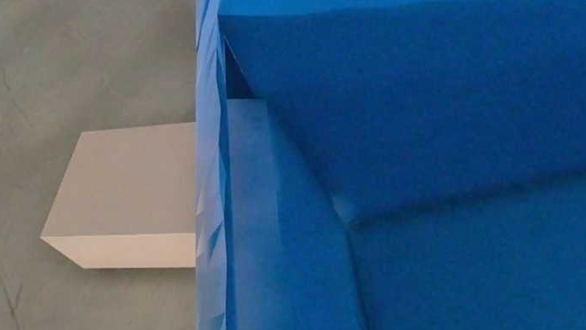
Range to pixel (x=95, y=74)?
Answer:
200mm
Tell me the distance between the camera and pixel (x=353, y=113).
Answer:
103mm
Please report the distance between the lens and pixel (x=251, y=259).
Answer:
80mm
In the actual world, pixel (x=366, y=322) is how far from pixel (x=251, y=259)?
Answer:
53mm
Looking at this photo, would you say pixel (x=73, y=107) is nearer to the camera than pixel (x=508, y=311)?
Answer:
no
What distance separates pixel (x=366, y=322) from the camera?
Answer:
124mm
Please tell me the depth of pixel (x=447, y=136) as seen from the camera.
Answer:
113mm
I'd like to know the distance between pixel (x=73, y=107) and pixel (x=353, y=113).
Answer:
128mm
